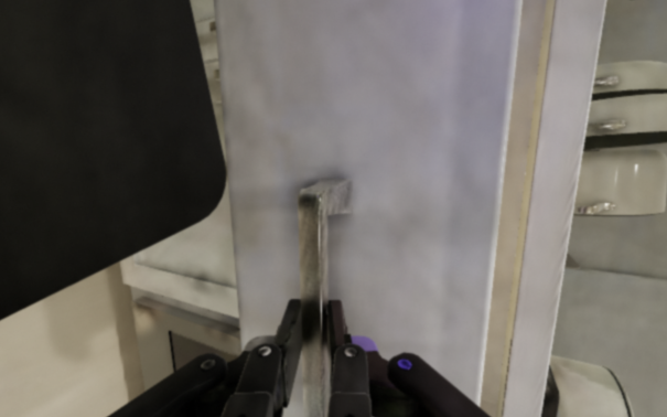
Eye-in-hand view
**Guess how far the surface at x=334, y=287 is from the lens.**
6.7 inches

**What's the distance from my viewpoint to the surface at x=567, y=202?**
10.8 inches

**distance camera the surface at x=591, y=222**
31.1 inches

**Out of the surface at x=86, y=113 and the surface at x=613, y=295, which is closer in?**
the surface at x=86, y=113

